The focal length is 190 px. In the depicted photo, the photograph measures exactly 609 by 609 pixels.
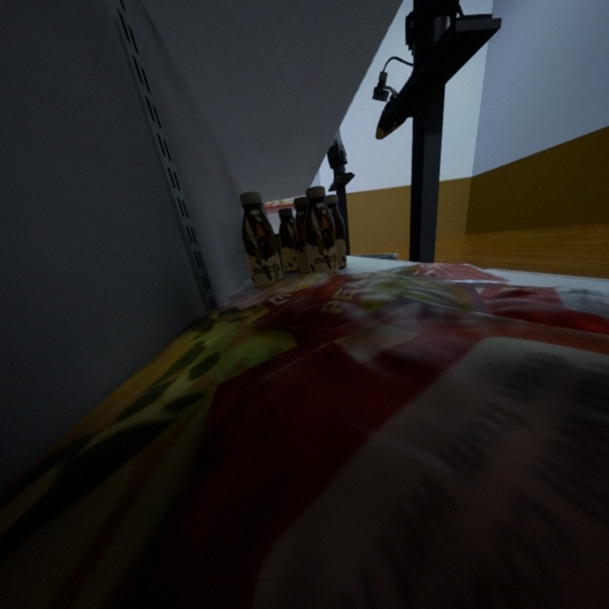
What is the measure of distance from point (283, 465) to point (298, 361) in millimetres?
32

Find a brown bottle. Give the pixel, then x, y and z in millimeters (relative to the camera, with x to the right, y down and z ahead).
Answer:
(325,227), at (35, -132, 326)

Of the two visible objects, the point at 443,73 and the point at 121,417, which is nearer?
the point at 121,417

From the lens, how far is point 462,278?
19.1 cm

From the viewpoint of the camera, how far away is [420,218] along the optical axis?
466mm

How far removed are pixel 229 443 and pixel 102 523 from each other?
1.21 inches

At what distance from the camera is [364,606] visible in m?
0.017

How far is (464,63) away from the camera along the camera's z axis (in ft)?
1.222

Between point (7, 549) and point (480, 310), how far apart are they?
0.601 ft

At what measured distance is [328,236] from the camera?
0.332 m

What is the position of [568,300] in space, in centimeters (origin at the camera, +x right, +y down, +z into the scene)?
(13.9, -0.2, 10.0)

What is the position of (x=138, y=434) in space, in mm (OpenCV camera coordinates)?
(-54, 43, 59)

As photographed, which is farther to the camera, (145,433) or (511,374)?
(145,433)

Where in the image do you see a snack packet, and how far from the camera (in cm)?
(261, 296), 16.2 cm

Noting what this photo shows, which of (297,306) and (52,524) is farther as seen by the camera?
(297,306)

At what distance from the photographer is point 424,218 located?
46.5 cm

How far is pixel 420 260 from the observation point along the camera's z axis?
49.3cm

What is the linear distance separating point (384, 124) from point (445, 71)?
0.252 m

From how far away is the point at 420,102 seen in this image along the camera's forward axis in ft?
1.360
